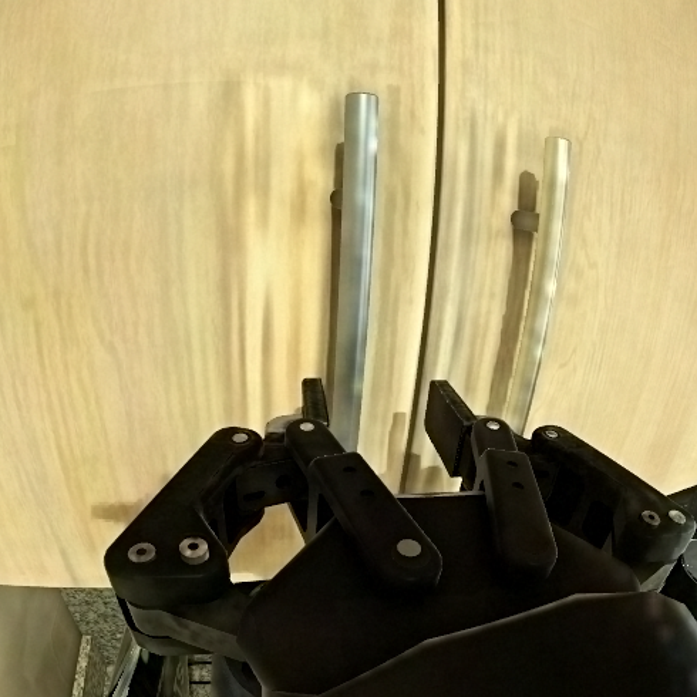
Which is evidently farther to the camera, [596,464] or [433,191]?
[433,191]

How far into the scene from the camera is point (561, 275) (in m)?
0.23

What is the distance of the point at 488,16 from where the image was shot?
0.17m

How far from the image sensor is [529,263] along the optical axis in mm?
219

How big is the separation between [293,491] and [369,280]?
8.3 cm

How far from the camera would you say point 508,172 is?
19.9cm

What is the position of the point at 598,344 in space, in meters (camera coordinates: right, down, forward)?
(0.156, -0.006, 0.251)

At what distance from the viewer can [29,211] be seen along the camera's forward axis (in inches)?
5.80

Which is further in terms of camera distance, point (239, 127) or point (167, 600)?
point (239, 127)

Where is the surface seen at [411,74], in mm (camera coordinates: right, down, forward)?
(30, -121, 172)

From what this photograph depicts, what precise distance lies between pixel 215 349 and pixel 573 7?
26.4 centimetres

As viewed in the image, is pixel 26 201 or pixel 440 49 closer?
pixel 26 201

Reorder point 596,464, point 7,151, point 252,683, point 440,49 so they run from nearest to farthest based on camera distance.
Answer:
point 252,683
point 596,464
point 7,151
point 440,49

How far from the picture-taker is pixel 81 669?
0.52 m

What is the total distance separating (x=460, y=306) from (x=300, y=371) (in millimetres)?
84

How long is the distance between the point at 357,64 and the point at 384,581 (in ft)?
0.61

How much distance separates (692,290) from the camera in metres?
0.26

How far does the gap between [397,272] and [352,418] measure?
0.228 feet

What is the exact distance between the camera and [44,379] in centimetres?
17.1

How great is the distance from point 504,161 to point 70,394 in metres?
0.23

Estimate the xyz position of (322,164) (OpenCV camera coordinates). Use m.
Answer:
(-0.009, -0.077, 0.177)

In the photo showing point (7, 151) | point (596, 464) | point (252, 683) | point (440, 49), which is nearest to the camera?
point (252, 683)

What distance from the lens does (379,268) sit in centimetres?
19.9
